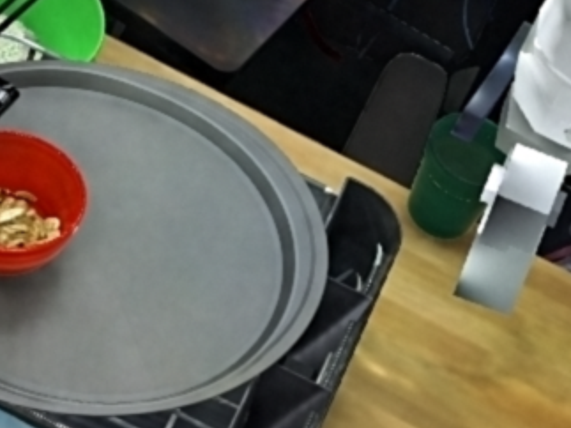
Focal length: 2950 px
The camera sees the red bowl at (x=50, y=168) at a depth of 6.7 feet.
The z-distance from the camera to point (x=89, y=92) is 7.2 feet.
The camera sees point (x=124, y=275) at a depth of 6.8 feet.
From point (x=89, y=92) to the red bowl at (x=50, y=168) it is 0.5 feet.
